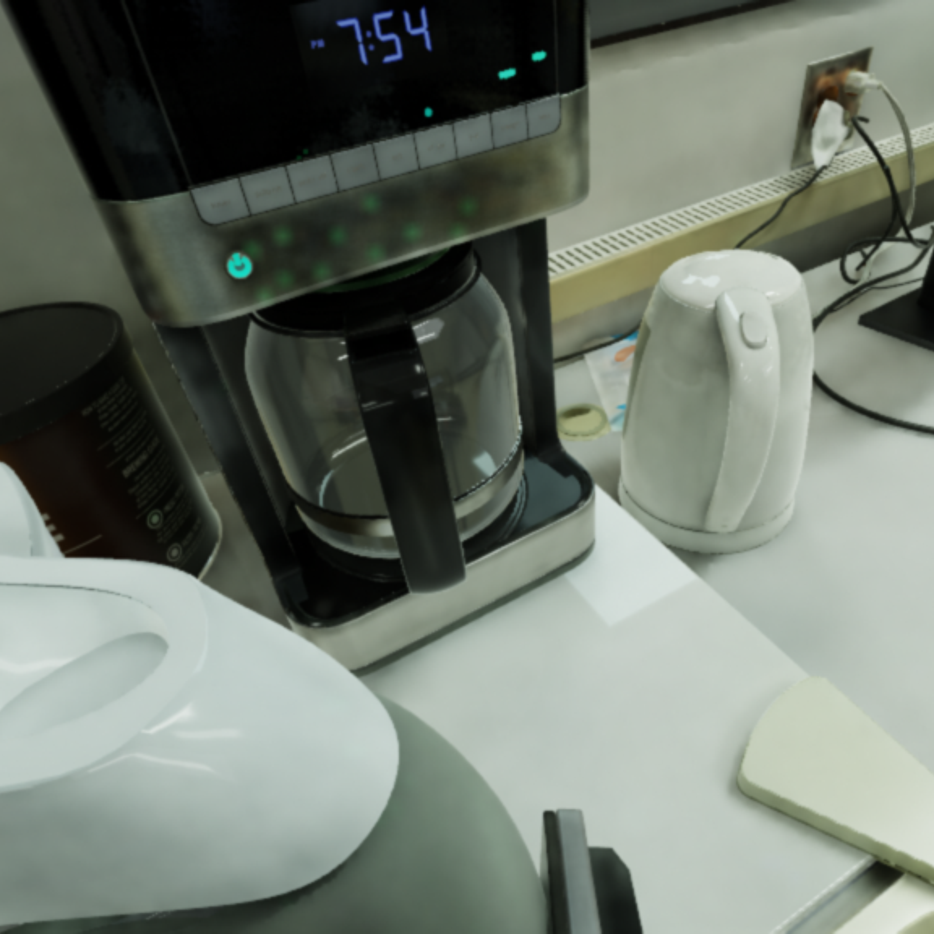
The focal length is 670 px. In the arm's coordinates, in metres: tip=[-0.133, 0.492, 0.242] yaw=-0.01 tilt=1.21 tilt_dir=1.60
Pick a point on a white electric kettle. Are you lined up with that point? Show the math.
White electric kettle: at (712, 321)
Where the gripper would land if lowered straight down: below the image
Error right in the image: about 0.156 m
Error up in the image: about 0.396 m
Image right, in the arm's axes = (cos(yaw), sin(yaw)) = (cos(-0.01), sin(-0.01)) = (1.000, -0.010)
Image up, in the arm's axes = (-sin(yaw), cos(yaw)) = (0.010, 1.000)
Move = error right * image right + error up * image up = 0.156 * (1.000, -0.010) + 0.396 * (0.010, 1.000) = (0.160, 0.394) m
New position = tip + move = (-0.133, 0.492) + (0.160, 0.394) = (0.027, 0.886) m
Length of the move = sqrt(0.160^2 + 0.394^2) = 0.425 m
Lined up (within 0.02 m)? 0.425 >= 0.02, so no
